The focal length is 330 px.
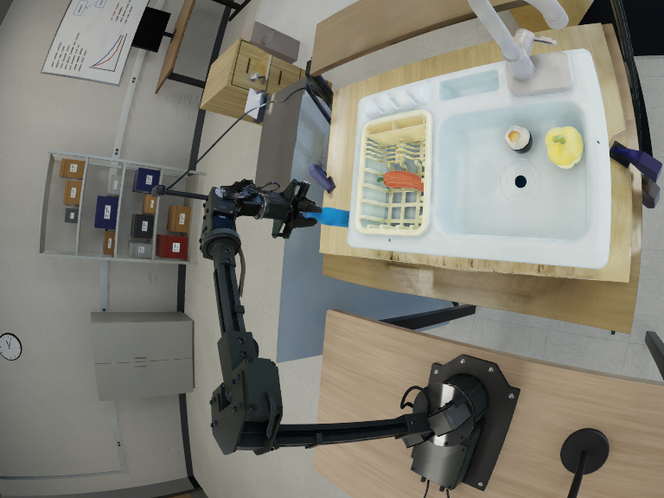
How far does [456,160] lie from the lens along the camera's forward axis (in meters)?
0.446

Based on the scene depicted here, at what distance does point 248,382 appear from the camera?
0.232 metres

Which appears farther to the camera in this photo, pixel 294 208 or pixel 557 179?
pixel 294 208

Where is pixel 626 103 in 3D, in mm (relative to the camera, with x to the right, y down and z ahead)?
(399, -197, 283)

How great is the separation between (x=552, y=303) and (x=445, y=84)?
34.3 centimetres

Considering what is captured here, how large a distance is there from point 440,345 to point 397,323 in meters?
0.304

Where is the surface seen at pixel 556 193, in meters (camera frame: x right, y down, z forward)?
(0.284, -0.071, 0.343)

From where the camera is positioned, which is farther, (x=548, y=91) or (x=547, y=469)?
(x=547, y=469)

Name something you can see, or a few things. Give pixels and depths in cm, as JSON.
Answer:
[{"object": "blue bottle", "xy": [331, 220], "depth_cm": 54.3}, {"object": "red chili pepper", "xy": [399, 180], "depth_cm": 48.8}, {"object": "gray faucet spout", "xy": [516, 54], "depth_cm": 27.4}, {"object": "yellow dish rack", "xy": [387, 134], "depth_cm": 47.9}, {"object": "yellow bell pepper", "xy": [571, 145], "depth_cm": 28.8}]

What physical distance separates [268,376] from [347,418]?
0.491 m

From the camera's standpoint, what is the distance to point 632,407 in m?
0.264

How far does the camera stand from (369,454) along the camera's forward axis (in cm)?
59.3

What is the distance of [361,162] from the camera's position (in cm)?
50.9

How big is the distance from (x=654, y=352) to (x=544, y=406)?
535 millimetres

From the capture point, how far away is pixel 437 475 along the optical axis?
1.392ft

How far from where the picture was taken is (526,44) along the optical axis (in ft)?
0.917

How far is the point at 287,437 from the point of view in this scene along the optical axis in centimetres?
26.0

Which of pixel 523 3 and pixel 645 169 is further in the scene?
pixel 523 3
